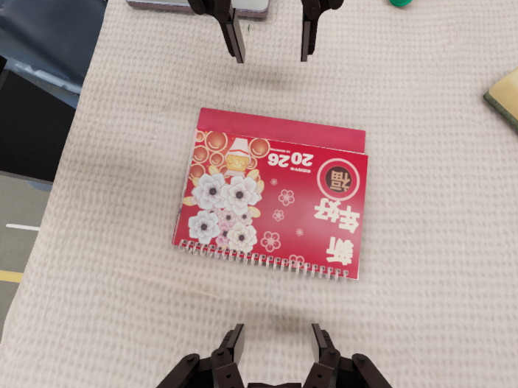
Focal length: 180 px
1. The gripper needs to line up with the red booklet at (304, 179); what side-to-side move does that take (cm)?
That's 3.0 centimetres right.
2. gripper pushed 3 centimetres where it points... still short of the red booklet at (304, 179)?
No.
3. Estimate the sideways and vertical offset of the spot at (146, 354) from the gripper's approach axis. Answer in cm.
To line the gripper up with the spot at (146, 354) in its own frame, it should move 14.1 centimetres left and 3.5 centimetres down.
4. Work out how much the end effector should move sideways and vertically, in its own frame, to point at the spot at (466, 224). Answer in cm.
It's 22.1 centimetres right and 10.3 centimetres up in the gripper's frame.
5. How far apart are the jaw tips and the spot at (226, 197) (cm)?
The spot at (226, 197) is 14.7 centimetres away.
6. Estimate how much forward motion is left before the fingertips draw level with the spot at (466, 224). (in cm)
I'd say 3.3 centimetres.
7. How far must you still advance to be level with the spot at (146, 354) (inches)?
About 1.2 inches.
